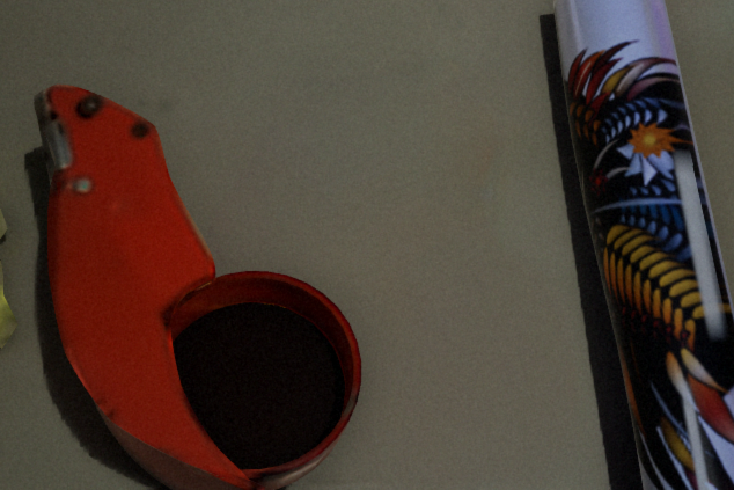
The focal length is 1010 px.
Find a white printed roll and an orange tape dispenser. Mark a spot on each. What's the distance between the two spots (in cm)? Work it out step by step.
White printed roll: at (665, 219), depth ~ 40.3 cm
Orange tape dispenser: at (124, 257), depth ~ 35.4 cm
Gap in the image plane ~ 20.0 cm
Depth gap = 40.3 - 35.4 = 4.9 cm
Total distance = sqrt(gap in the image plane**2 + depth gap**2) = sqrt(20.0**2 + 4.9**2) = 20.6 cm
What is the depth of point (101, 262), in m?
0.351
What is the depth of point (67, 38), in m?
0.444
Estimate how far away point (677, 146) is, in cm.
42.0
